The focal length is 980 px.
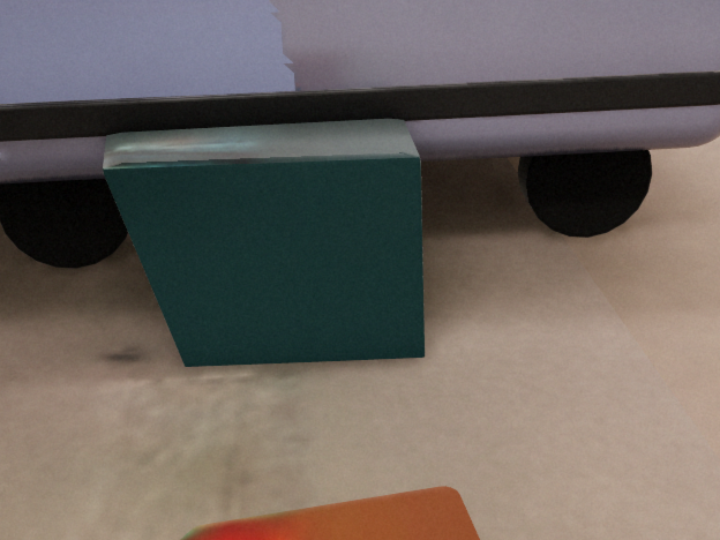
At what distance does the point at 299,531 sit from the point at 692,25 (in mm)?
546

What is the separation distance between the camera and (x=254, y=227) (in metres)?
0.715

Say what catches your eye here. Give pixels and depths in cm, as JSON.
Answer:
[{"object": "dark teal box", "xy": [256, 287], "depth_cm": 72.6}]

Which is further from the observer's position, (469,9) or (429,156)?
(429,156)

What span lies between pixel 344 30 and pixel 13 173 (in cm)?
29.4

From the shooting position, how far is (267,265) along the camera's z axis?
0.722 m

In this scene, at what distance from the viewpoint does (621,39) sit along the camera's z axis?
0.789 metres

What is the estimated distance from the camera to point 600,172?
2.975 ft

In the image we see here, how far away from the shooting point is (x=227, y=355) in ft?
2.425

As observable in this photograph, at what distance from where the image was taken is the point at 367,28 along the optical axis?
767 millimetres

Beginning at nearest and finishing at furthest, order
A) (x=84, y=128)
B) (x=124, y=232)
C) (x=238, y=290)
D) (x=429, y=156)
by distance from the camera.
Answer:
(x=238, y=290) < (x=84, y=128) < (x=429, y=156) < (x=124, y=232)

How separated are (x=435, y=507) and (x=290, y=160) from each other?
31.3 cm

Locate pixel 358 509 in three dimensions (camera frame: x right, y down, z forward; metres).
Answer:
(-0.001, 0.116, 0.474)

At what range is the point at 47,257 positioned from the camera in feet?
2.929

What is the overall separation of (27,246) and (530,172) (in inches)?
18.19

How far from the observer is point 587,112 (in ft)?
2.669

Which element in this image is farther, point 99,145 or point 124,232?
point 124,232

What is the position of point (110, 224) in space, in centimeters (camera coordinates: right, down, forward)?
(-22.5, -4.1, 88.5)
